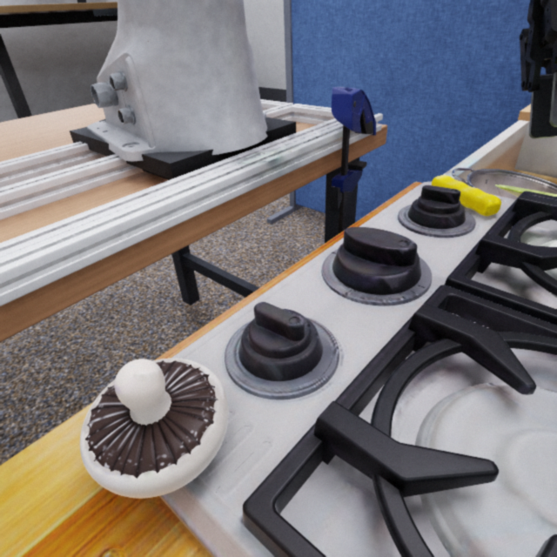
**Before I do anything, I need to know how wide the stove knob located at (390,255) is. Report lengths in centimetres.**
About 4.5 cm

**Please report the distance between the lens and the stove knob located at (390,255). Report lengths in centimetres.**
About 19.5 cm

